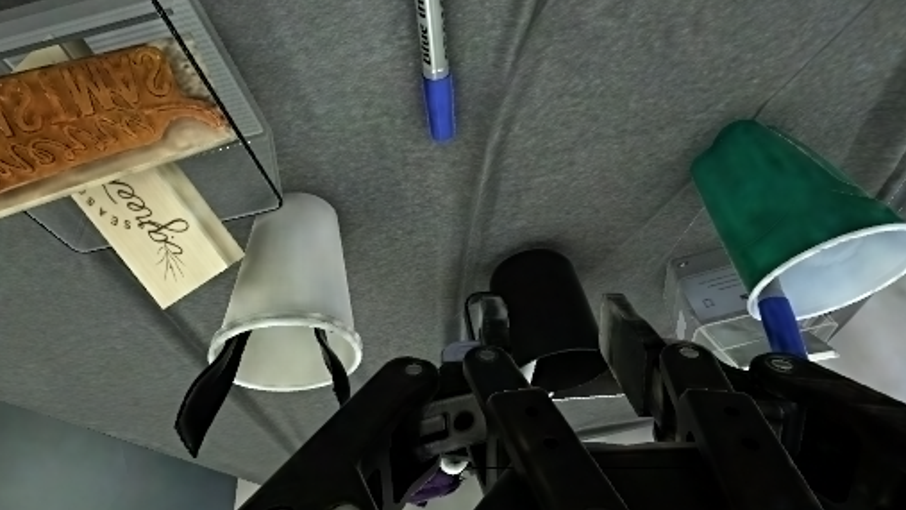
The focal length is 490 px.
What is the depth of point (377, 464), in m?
0.096
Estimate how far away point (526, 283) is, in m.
0.403
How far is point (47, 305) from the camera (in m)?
0.409
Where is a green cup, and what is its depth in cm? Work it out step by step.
Location: (792, 224)
Endpoints: (748, 295), (837, 168)
Size in the image = √((837 − 748)² + (295 − 168)²) = 155 px
True size ≈ 9.6 cm
Distance from the camera = focal length × true size / size in the image = 490 × 9.6 / 155 = 30.3 cm
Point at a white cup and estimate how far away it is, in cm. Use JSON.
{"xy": [276, 263], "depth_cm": 29.7}
